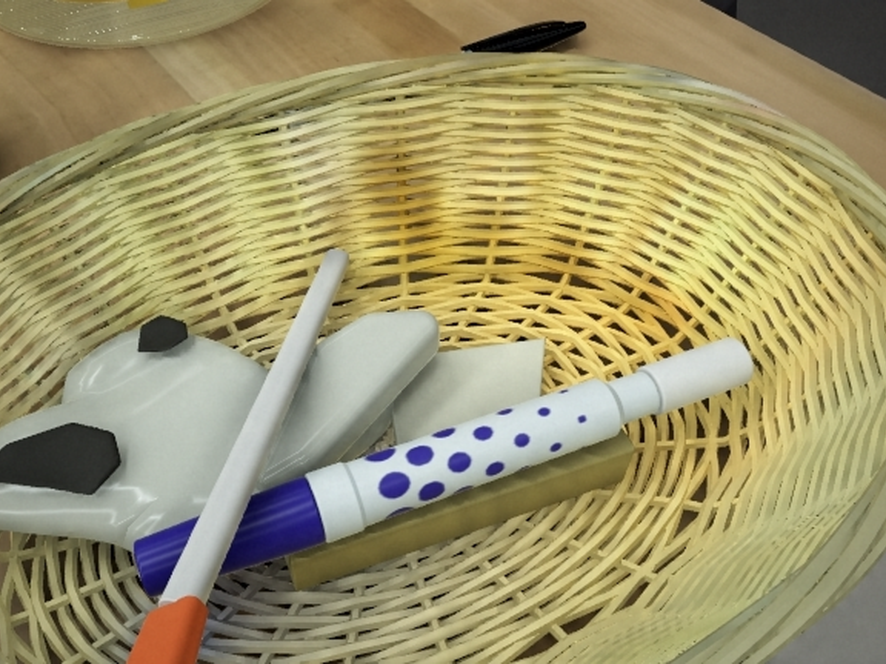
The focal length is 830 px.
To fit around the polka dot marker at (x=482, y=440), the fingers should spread 14 mm.
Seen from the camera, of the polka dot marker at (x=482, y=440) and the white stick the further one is the polka dot marker.
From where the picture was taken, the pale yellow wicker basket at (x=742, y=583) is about 155 mm away.
